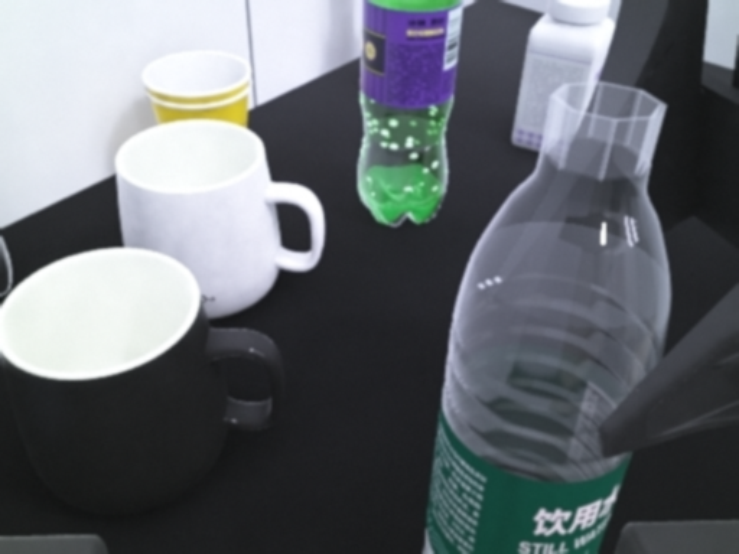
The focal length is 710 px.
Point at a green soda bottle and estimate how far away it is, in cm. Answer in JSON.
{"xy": [401, 52], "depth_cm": 42.5}
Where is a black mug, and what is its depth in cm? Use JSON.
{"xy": [143, 380], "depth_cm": 27.9}
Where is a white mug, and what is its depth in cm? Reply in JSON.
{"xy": [175, 201], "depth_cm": 37.2}
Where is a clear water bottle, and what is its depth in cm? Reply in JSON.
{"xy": [523, 417], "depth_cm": 18.3}
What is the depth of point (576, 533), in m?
0.207
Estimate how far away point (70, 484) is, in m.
0.302
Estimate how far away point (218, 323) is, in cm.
42.9
